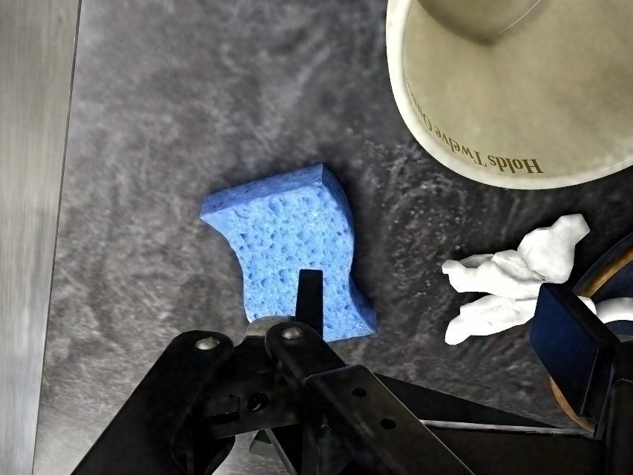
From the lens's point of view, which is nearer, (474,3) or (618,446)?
(618,446)

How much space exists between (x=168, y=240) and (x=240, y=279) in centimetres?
5.2

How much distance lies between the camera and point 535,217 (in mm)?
307

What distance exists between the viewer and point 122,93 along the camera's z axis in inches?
10.70

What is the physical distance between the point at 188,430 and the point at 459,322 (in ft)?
0.854

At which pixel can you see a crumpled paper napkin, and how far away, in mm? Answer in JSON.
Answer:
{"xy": [490, 275], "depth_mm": 303}

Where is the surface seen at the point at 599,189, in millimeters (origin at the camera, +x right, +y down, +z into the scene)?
(152, -26, 294)

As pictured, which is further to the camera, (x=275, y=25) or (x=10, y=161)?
(x=10, y=161)

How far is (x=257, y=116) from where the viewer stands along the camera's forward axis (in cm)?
27.6

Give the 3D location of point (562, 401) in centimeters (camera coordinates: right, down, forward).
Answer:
(15.9, 10.7, 35.3)

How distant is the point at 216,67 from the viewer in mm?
262

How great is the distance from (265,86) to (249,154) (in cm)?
4.0

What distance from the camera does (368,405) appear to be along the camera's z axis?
91 millimetres

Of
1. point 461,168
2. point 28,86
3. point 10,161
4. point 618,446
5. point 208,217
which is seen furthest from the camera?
point 10,161

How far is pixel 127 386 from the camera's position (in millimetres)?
424

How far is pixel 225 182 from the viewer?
30.2 cm

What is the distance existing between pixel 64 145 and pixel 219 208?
0.093 m

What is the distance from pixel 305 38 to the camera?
0.251 m
